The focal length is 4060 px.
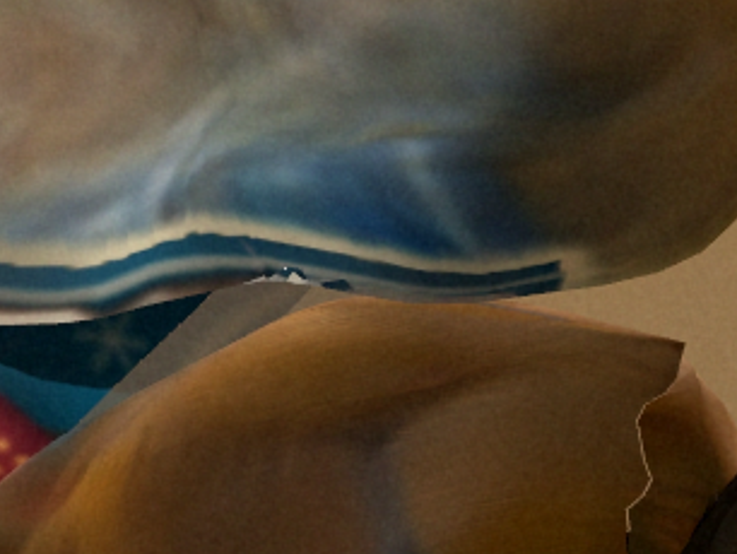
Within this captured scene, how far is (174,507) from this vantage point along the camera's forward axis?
41.2cm

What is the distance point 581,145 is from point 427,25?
22 millimetres

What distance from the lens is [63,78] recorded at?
446 millimetres

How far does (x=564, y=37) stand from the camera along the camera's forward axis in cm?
40.0

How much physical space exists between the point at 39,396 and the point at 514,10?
0.102 meters

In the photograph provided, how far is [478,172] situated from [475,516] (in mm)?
35

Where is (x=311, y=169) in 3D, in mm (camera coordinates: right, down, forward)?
(-6, -11, 414)

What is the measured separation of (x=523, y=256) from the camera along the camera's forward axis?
15.79 inches

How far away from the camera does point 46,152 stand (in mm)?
443

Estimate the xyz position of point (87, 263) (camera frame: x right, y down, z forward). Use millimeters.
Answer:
(-30, -1, 439)

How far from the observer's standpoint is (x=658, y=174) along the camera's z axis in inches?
15.49

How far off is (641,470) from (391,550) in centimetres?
2.5

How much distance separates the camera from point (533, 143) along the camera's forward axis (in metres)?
0.397

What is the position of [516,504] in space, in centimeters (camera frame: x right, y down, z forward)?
(1.4, 2.1, 38.4)

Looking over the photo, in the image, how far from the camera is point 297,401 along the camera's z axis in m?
0.409

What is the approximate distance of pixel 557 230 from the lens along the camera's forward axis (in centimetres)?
39.8

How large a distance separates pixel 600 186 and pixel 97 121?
0.069 meters
